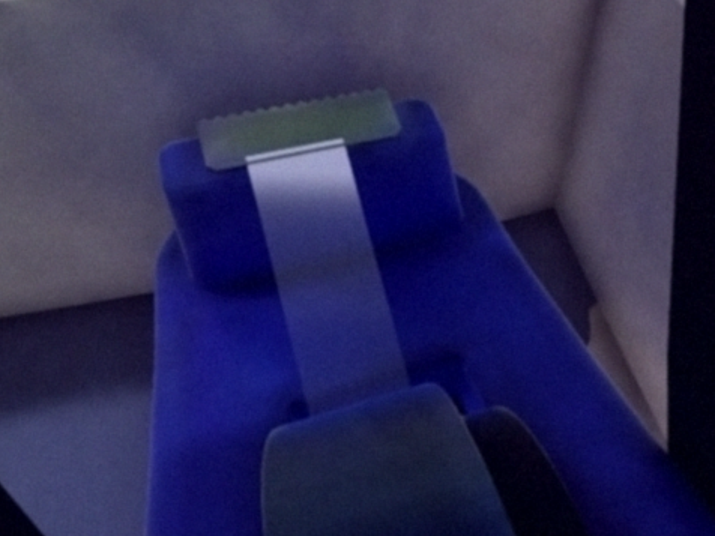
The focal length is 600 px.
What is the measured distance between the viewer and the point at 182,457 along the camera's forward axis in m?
0.068

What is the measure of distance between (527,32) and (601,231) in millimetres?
41

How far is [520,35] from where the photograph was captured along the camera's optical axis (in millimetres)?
105

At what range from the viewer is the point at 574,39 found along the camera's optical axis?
108 mm

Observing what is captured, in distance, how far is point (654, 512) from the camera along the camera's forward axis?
47mm

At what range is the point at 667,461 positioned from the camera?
52 millimetres

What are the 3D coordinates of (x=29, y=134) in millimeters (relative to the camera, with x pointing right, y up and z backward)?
(-44, 18, -106)

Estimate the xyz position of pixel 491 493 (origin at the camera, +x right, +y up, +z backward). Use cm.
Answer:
(0.7, -1.3, -3.2)

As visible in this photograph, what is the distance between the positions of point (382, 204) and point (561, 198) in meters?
0.070

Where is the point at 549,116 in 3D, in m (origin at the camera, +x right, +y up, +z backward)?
(0.039, 0.030, -0.121)

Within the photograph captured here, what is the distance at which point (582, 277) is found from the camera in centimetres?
13.3

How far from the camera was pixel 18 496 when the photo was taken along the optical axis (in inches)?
4.80

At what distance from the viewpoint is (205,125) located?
8.3 cm

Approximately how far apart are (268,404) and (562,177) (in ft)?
0.303

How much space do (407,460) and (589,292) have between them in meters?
0.109

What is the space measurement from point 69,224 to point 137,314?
0.024 metres

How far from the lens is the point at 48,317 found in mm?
136

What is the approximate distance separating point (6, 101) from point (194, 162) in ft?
0.117
